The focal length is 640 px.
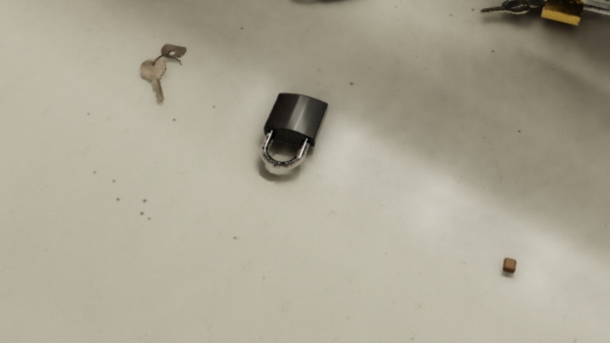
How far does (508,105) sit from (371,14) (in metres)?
0.116

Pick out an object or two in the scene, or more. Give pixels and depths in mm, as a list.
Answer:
- gold padlock (555, 2): 434 mm
- keys (155, 71): 414 mm

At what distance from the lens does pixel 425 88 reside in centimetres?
40.7

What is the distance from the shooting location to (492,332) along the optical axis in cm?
31.6

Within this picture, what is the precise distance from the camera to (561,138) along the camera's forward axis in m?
0.383

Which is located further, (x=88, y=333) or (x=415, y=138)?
(x=415, y=138)

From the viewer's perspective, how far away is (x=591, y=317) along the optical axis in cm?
32.0

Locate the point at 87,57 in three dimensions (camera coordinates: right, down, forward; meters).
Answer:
(-0.146, -0.077, 0.426)

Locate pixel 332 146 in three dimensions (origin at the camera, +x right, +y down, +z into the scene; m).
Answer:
(0.016, -0.015, 0.381)

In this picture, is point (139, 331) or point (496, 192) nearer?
point (139, 331)

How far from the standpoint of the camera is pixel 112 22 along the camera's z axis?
0.445 metres

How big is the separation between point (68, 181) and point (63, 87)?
76mm

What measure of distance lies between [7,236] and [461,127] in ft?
0.877

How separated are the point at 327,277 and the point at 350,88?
13.2cm

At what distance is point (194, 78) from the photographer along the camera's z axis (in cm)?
41.4

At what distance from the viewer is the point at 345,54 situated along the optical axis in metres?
0.425

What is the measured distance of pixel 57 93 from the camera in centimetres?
40.8

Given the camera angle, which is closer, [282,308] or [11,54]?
[282,308]
